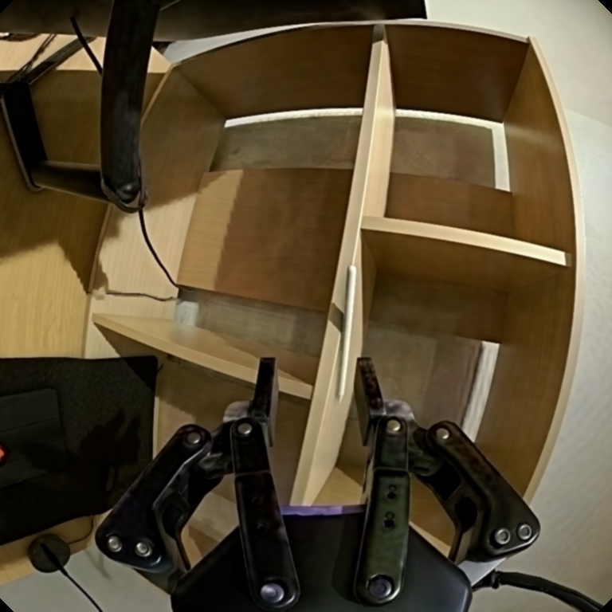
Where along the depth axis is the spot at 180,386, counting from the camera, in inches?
25.5
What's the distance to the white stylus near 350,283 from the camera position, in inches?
11.0
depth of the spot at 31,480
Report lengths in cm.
31.4
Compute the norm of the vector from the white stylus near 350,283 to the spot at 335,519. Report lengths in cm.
22.9
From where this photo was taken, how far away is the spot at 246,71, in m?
0.495
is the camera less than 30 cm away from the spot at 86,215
No
